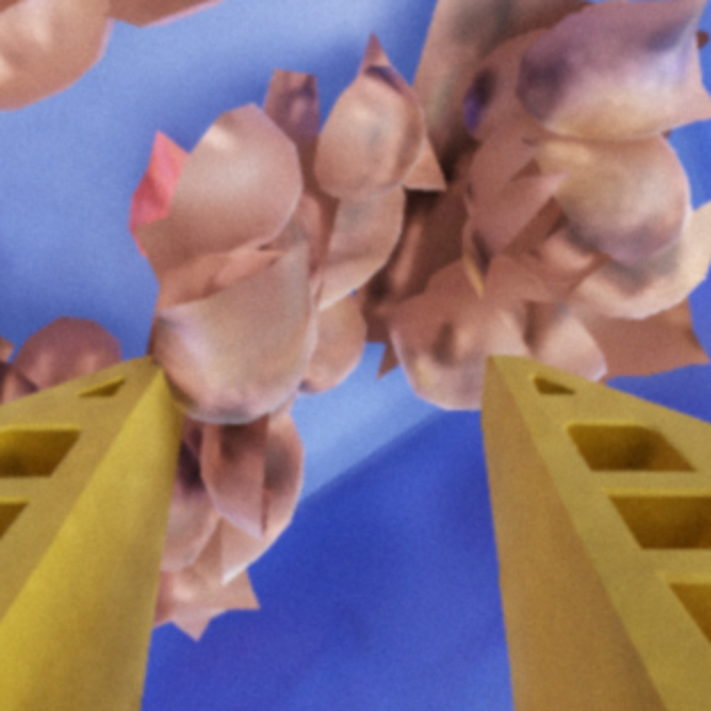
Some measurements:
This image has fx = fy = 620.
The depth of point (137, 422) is 8.2 cm.
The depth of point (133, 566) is 8.5 cm.
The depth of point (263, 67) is 11.8 cm.
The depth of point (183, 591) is 15.4 cm.
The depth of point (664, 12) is 9.1 cm.
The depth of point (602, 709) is 5.9 cm.
